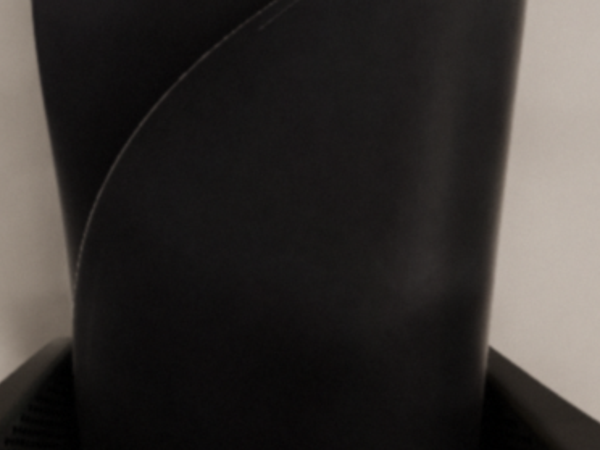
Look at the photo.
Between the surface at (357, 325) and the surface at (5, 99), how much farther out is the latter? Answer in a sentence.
Seen from the camera, the surface at (5, 99) lies further off than the surface at (357, 325) by about 5.8 cm.
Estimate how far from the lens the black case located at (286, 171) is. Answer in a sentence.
The black case located at (286, 171) has a depth from the camera of 7.0 cm.
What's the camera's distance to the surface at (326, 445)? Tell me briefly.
The depth of the surface at (326, 445) is 8.0 cm.
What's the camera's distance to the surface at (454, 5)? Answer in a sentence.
In camera coordinates, the surface at (454, 5) has a depth of 6.3 cm.
